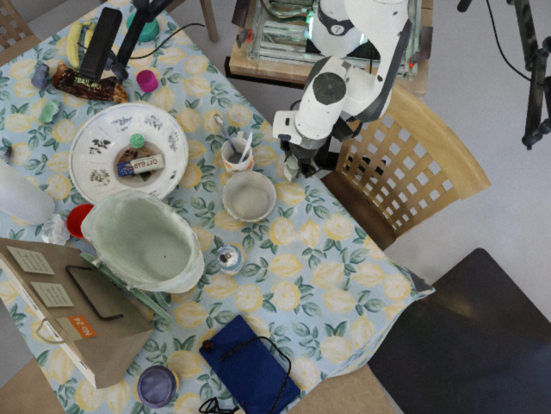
- What is the depth value of the wooden chair located at 414,109 in m?
- 1.1 meters
- What is the depth value of the large white patterned bowl located at 145,120 in m?
- 1.3 meters
- What is the depth value of the spot at pixel 50,5 in m?
- 2.4 meters
- What is the depth value of the spot at pixel 473,102 in m?
- 2.2 meters
- What is the depth value of the bin located at 129,256 in m?
- 1.1 meters
